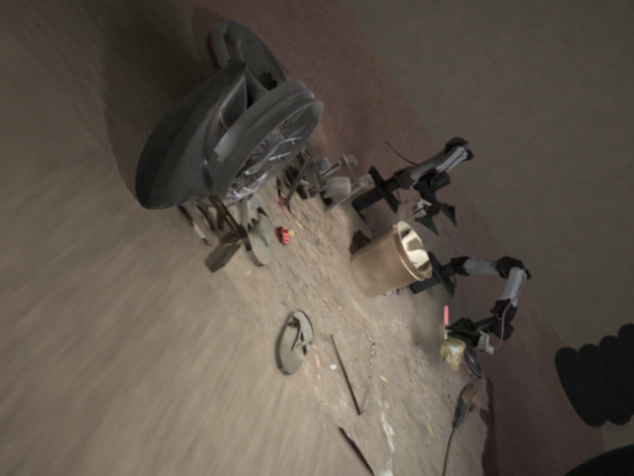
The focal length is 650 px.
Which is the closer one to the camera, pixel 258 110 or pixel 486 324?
pixel 258 110

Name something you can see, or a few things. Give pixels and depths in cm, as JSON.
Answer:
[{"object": "beige plastic bucket", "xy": [389, 253], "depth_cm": 256.1}]

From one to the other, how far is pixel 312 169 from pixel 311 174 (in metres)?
0.019

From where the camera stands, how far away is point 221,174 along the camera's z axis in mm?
1920

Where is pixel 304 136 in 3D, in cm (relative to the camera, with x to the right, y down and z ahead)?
(-4.3, -34.0, 219.4)

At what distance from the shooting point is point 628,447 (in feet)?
8.698

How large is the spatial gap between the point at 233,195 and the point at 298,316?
439 mm

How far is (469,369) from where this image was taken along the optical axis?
323.8 cm

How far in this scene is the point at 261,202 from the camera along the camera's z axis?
2222 millimetres

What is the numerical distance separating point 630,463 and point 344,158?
1.650m

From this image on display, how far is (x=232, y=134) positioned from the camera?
1.840 m

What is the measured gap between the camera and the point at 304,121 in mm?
2169

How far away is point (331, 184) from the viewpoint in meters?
2.616

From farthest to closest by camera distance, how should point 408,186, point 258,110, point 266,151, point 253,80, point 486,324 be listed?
1. point 408,186
2. point 486,324
3. point 253,80
4. point 266,151
5. point 258,110

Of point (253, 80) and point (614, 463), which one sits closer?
point (253, 80)

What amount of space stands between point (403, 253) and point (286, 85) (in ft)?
2.995

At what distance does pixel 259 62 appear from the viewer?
266.0 cm

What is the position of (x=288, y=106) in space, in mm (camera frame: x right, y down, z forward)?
(-82, -377, 1870)
